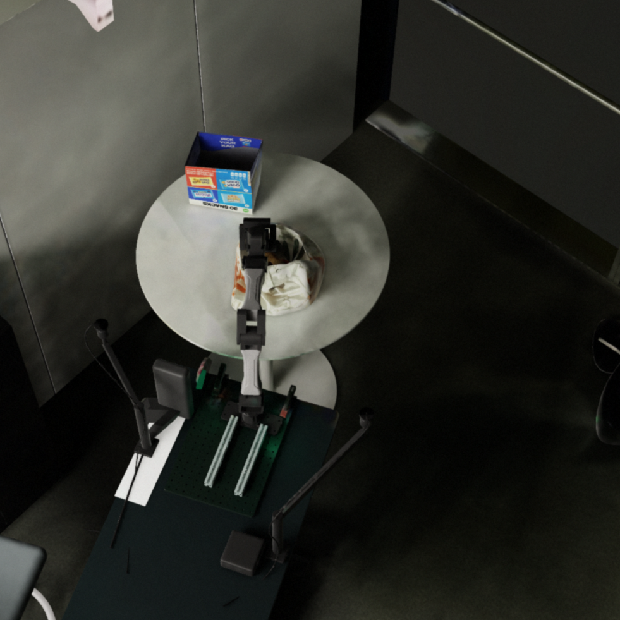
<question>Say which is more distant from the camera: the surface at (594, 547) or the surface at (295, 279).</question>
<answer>The surface at (594, 547).</answer>
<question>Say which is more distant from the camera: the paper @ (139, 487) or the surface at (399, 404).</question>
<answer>The surface at (399, 404).</answer>
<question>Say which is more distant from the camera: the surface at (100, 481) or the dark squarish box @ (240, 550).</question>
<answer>The surface at (100, 481).</answer>
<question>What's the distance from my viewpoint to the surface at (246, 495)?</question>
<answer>~13.4ft.</answer>
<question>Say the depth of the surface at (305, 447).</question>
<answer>~13.8ft.</answer>
